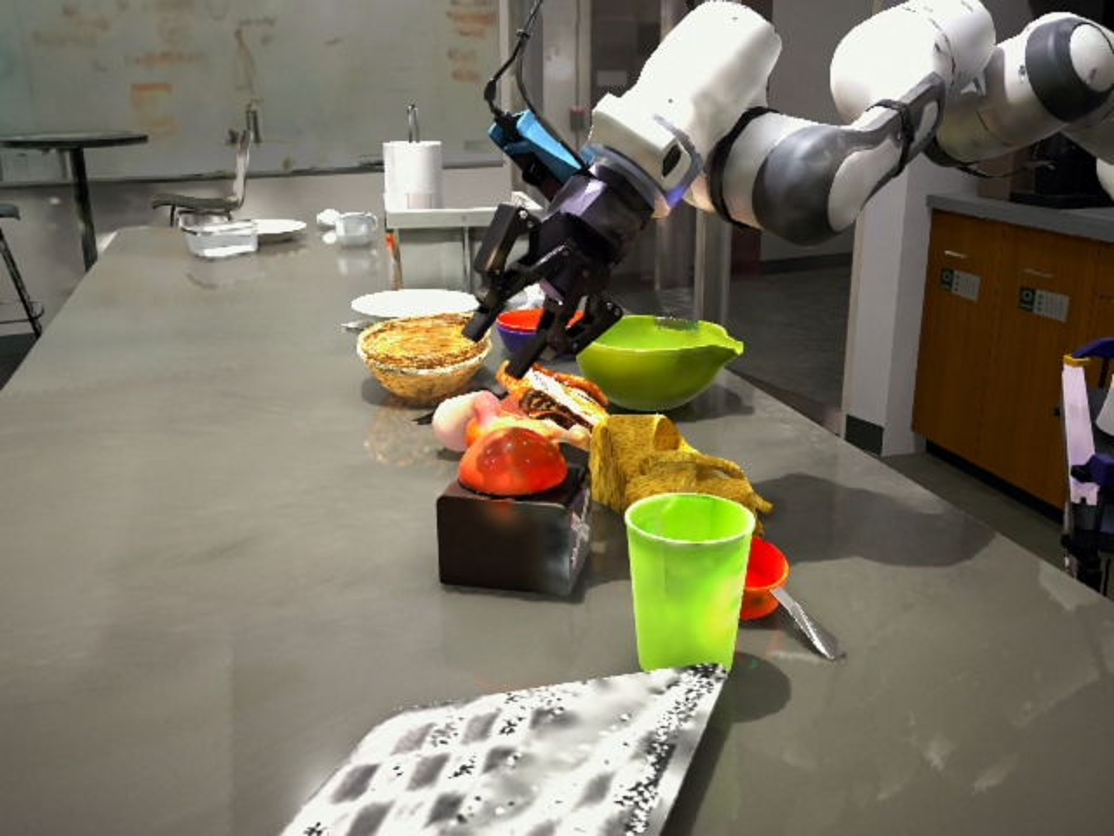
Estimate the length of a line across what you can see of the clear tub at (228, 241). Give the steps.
Real size ~ 15.8 cm
Opposite edges: (188, 243), (257, 235)
Apparent size = sqrt((257 - 188)**2 + (243 - 235)**2) = 69 px
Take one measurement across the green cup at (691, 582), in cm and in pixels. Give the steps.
Real size ~ 7.5 cm
Opposite edges: (632, 582), (744, 582)
Apparent size = 744 - 632 = 112 px
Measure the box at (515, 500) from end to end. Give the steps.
Real size ~ 13.1 cm
Opposite edges: (507, 590), (522, 428)
Apparent size = sqrt((522 - 507)**2 + (590 - 428)**2) = 163 px
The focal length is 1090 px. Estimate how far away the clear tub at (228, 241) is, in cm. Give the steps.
Distance from the camera = focal length * real size / apparent size = 1090 * 15.8 / 69 = 249.6 cm
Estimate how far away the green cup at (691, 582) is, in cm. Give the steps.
Distance from the camera = focal length * real size / apparent size = 1090 * 7.5 / 112 = 73.0 cm
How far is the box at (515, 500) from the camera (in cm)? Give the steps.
Distance from the camera = focal length * real size / apparent size = 1090 * 13.1 / 163 = 87.6 cm
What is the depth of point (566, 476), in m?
0.90
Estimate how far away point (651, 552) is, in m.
0.71
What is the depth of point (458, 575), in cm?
88.2
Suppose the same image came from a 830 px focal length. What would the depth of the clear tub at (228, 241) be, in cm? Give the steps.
Distance from the camera = focal length * real size / apparent size = 830 * 15.8 / 69 = 190.1 cm
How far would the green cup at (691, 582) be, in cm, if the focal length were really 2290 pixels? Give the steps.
Distance from the camera = focal length * real size / apparent size = 2290 * 7.5 / 112 = 153.3 cm
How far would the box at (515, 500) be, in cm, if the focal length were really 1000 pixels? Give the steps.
Distance from the camera = focal length * real size / apparent size = 1000 * 13.1 / 163 = 80.4 cm
